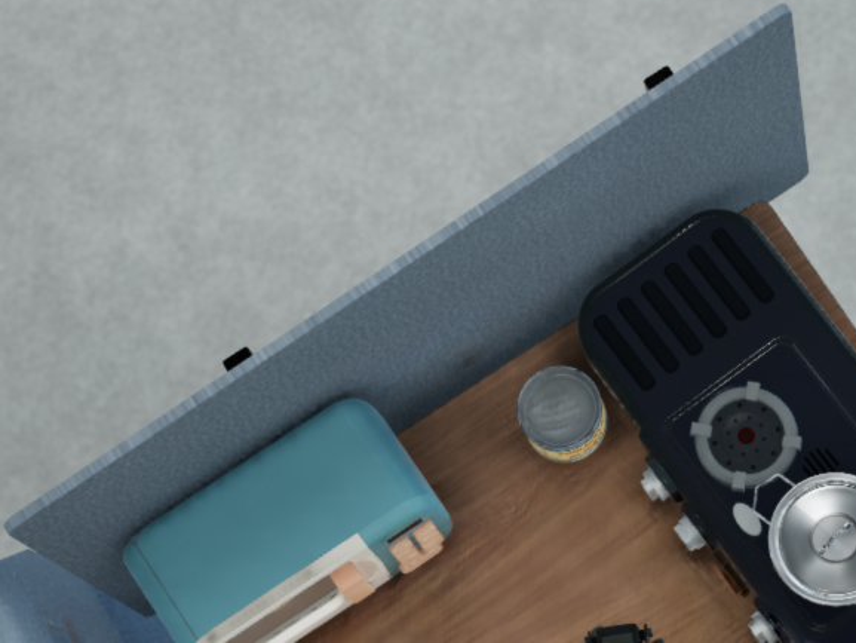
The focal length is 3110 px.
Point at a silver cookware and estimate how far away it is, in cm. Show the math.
Location: (846, 521)
Opposite edges: (835, 472), (835, 605)
Apparent size = 605 - 472 = 133 px
Physical size ≈ 10.1 cm
Depth = focal length × physical size / apparent size = 3110 × 10.1 / 133 = 236.2 cm
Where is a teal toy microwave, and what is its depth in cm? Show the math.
Location: (266, 533)
Opposite edges: (163, 623), (412, 461)
Apparent size = √((412 - 163)² + (623 - 461)²) = 297 px
Physical size ≈ 22.2 cm
Depth = focal length × physical size / apparent size = 3110 × 22.2 / 297 = 232.5 cm
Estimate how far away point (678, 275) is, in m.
2.442
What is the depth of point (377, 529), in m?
2.311
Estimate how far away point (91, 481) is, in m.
2.187
